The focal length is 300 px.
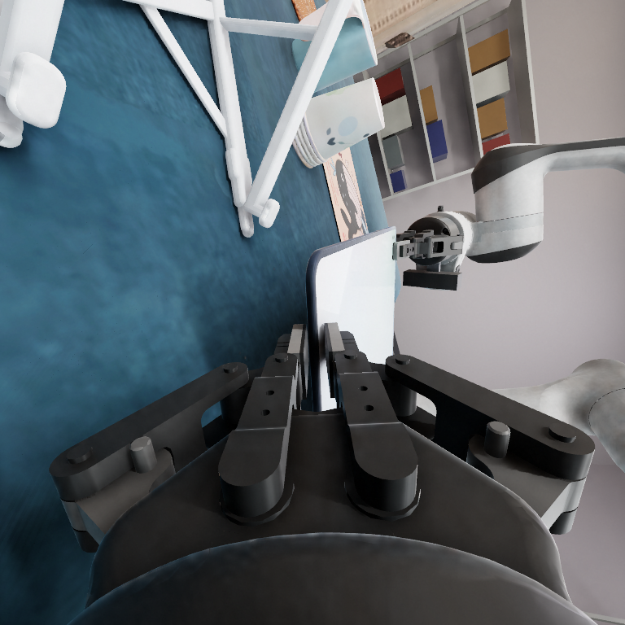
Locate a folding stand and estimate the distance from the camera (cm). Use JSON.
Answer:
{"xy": [239, 170], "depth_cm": 23.0}

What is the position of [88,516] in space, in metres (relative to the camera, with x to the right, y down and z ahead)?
(-0.049, 0.045, 0.067)

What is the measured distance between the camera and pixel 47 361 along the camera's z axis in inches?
4.45

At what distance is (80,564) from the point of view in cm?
11.1

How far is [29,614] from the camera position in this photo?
3.83 inches

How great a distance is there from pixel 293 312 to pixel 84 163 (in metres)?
0.19

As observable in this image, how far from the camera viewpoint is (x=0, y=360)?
102 millimetres

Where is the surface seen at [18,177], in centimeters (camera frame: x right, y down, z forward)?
(-11.1, -5.1, 11.5)

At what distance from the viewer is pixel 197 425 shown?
0.09 meters

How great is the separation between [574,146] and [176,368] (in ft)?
1.93

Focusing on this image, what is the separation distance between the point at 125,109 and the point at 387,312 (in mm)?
306

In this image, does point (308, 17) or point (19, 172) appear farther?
point (308, 17)

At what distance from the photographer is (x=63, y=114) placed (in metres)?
0.13

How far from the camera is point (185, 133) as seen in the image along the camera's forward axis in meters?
0.20

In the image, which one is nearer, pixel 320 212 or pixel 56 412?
pixel 56 412

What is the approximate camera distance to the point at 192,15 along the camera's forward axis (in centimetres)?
21.6

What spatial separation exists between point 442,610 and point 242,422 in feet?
0.19

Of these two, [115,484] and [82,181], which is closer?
[115,484]
